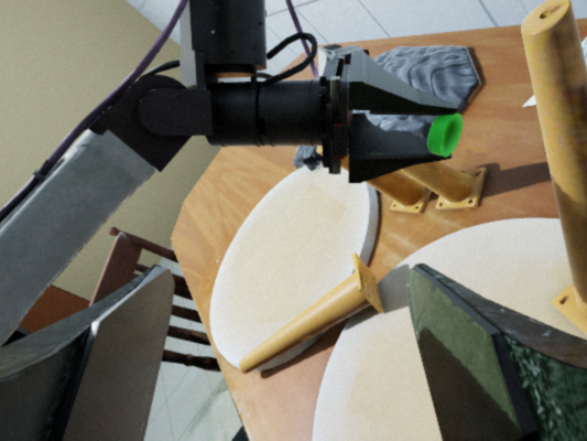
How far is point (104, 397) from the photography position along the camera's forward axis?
0.096 m

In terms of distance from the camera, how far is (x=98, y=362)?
0.093m

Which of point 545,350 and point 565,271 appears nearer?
point 545,350

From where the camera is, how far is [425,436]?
1.403ft

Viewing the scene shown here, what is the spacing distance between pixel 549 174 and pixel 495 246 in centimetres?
10.8

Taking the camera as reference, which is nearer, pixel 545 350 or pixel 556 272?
pixel 545 350

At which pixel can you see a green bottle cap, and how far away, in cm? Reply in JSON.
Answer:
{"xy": [439, 146], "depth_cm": 31.5}

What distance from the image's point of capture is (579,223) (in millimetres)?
298

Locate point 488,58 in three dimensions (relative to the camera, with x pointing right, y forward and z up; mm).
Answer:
(310, 680, 257)

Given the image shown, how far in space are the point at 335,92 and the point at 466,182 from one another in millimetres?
301

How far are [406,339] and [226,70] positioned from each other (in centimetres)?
35.6

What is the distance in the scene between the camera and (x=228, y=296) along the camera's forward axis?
0.866 m

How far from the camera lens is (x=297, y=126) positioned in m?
0.359

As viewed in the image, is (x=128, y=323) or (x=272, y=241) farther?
(x=272, y=241)

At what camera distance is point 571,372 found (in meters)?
0.069

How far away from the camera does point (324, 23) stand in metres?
1.206

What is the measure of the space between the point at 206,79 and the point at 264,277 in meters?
0.483

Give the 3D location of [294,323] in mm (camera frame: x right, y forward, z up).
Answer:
(2, 608, -146)
